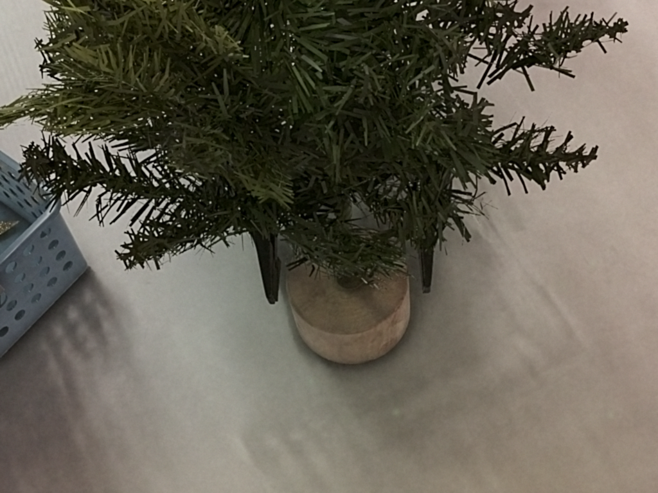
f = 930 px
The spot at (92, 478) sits 577 millimetres from the camera.
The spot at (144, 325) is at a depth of 626 millimetres.
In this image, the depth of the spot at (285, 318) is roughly 619 millimetres.
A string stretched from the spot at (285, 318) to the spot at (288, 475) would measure 105 millimetres.
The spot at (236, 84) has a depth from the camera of 332 millimetres.
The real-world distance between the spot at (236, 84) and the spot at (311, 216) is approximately 107 millimetres.
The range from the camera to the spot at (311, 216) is 426 millimetres.
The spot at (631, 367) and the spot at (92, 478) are 341 millimetres apart.
